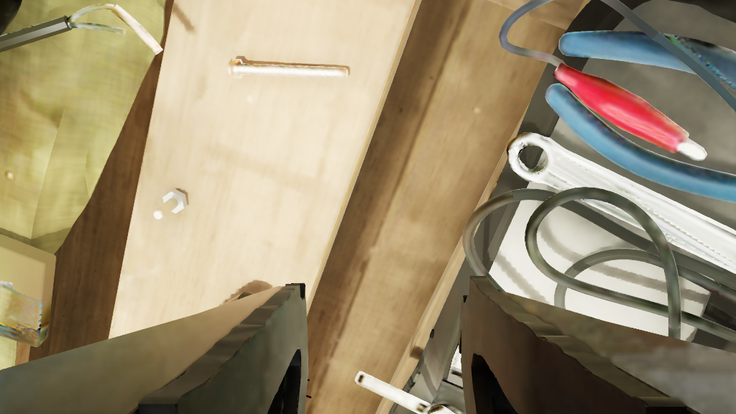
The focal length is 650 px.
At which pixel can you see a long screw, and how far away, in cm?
(333, 72), 26.4 cm

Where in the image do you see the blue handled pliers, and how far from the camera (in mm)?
(601,134), 230 mm

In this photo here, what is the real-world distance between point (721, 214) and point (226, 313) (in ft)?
0.76

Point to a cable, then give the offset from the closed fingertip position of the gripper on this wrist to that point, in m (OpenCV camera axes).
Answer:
(693,268), offset (0.119, 0.005, 0.136)

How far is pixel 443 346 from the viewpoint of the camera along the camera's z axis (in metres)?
0.28

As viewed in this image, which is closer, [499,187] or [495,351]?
[495,351]

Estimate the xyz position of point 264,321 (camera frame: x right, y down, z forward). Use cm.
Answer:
(-1.1, 1.2, 6.7)

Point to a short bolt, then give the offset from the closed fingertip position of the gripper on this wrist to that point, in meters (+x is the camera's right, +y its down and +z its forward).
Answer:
(175, 205), offset (-0.091, -0.019, 0.192)

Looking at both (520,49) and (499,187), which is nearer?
(520,49)

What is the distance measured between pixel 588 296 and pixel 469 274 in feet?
0.16

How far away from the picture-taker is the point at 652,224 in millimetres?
235

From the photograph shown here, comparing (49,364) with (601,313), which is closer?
(49,364)

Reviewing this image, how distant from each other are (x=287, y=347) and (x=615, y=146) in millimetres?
183

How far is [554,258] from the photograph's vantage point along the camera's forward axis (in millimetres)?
269

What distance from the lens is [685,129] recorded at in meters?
0.24

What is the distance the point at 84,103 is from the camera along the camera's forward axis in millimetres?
309

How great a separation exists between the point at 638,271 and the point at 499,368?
0.693ft

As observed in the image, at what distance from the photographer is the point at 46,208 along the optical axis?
323 mm

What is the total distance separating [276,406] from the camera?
0.09m

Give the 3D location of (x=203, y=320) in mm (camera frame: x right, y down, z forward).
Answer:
(-18, 12, 69)

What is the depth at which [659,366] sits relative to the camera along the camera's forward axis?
51 mm
